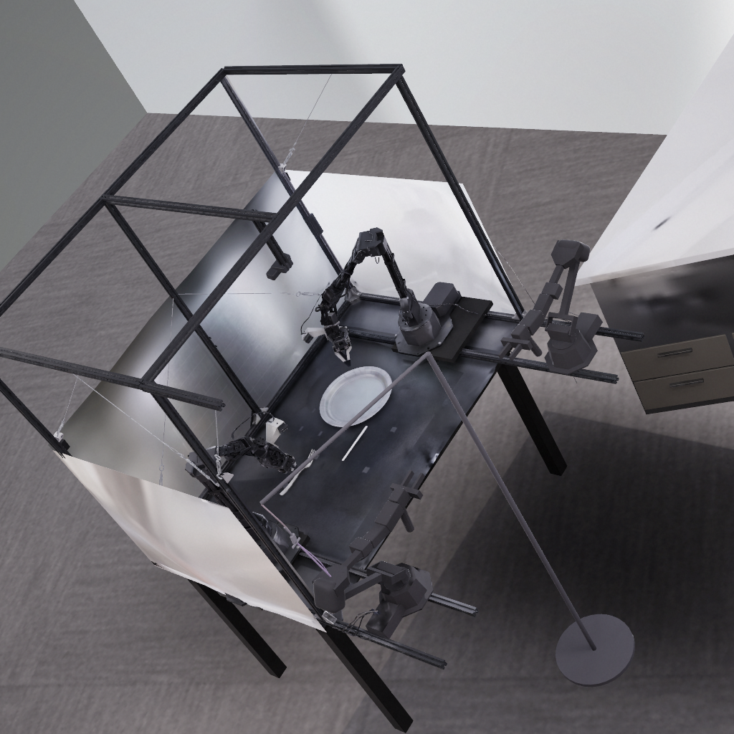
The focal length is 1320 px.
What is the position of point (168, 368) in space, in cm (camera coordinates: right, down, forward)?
(-63.0, 0.6, 420.6)

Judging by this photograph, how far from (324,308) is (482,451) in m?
1.00

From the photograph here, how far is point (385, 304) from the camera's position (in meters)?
4.71

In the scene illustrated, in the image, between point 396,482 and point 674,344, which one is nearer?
point 396,482

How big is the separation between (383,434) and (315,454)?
99.6 cm

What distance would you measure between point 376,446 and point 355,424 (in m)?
0.15

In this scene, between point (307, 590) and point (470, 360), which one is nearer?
point (307, 590)

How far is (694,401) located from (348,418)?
1.29 m

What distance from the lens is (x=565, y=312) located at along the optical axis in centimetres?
403.7

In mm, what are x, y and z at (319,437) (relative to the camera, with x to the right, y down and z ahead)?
(-158, 233, 4374)

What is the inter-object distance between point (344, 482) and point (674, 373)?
1297 millimetres

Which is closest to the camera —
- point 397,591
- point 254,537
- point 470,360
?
point 397,591

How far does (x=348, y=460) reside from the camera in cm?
424.0

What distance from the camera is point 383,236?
4195 mm

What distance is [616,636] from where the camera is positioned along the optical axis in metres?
4.24

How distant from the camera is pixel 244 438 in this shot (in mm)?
4061

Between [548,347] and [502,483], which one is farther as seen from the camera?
[548,347]

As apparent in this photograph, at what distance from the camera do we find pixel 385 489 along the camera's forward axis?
407.9 cm

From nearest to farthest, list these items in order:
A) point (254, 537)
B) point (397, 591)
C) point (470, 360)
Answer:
point (397, 591)
point (254, 537)
point (470, 360)

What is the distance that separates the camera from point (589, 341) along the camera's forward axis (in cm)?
411.2

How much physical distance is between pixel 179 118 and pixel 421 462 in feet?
4.23

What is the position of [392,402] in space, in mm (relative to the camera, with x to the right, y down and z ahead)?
(83, 116, 4341)

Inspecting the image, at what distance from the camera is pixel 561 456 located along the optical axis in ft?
15.74
